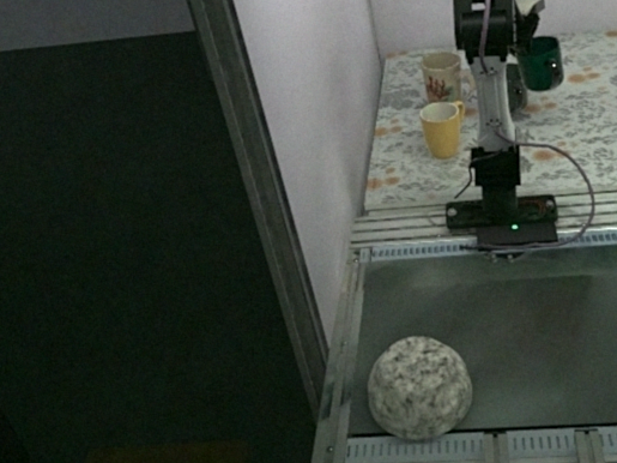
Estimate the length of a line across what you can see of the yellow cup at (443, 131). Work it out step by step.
Real span ≈ 12.3 cm
Edge pixels: (441, 102), (445, 159)
Apparent span = √((445 − 441)² + (159 − 102)²) = 57 px
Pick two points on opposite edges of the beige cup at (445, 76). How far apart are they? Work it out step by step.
Real span ≈ 10.6 cm
Edge pixels: (424, 81), (469, 72)
Apparent span = √((469 − 424)² + (81 − 72)²) = 46 px
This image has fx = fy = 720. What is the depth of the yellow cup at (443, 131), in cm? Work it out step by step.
Distance from the camera = focal length × real span / apparent span = 720 × 12.3 / 57 = 155.4 cm
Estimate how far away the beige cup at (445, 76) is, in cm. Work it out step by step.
Distance from the camera = focal length × real span / apparent span = 720 × 10.6 / 46 = 165.9 cm
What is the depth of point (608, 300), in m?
1.12
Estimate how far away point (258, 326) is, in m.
2.24
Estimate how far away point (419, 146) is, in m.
1.58
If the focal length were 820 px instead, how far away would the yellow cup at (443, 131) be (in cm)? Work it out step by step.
Distance from the camera = focal length × real span / apparent span = 820 × 12.3 / 57 = 176.9 cm
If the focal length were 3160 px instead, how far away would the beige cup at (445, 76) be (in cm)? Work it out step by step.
Distance from the camera = focal length × real span / apparent span = 3160 × 10.6 / 46 = 728.2 cm
